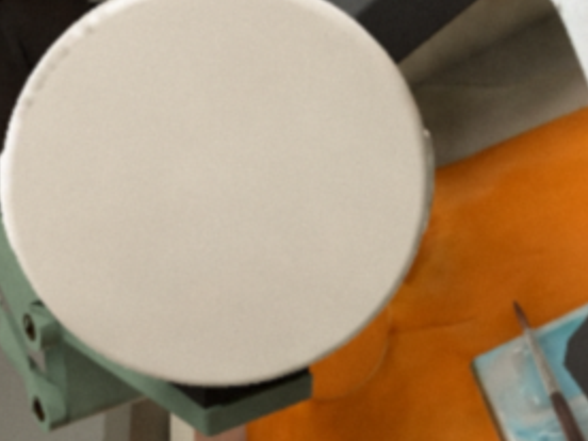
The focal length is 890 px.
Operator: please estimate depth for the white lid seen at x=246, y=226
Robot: 12.1 centimeters.
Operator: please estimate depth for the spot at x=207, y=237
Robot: 12.1 centimeters.
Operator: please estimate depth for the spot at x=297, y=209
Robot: 12.1 centimeters.
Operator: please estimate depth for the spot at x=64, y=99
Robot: 11.3 centimeters.
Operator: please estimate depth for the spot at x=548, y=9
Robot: 56.7 centimeters.
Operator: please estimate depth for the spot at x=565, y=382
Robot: 40.5 centimeters.
